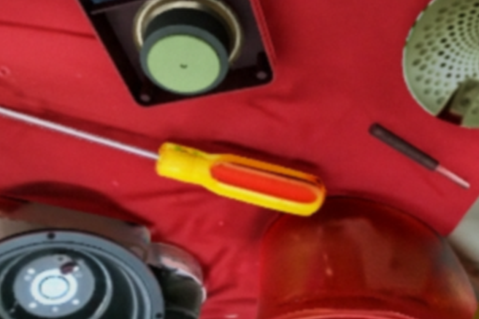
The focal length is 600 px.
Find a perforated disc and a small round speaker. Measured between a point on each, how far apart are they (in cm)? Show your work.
Perforated disc: at (475, 80), depth ≈ 27.2 cm
Small round speaker: at (213, 37), depth ≈ 24.0 cm
Difference across the image ≈ 12.0 cm
Depth difference = 27.2 − 24.0 = 3.2 cm
Total distance = √(difference across the image² + depth difference²) = √(12.0² + 3.2²) = 12.4 cm
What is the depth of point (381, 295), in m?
0.300
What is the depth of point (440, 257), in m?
0.349
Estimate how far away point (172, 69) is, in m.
0.252
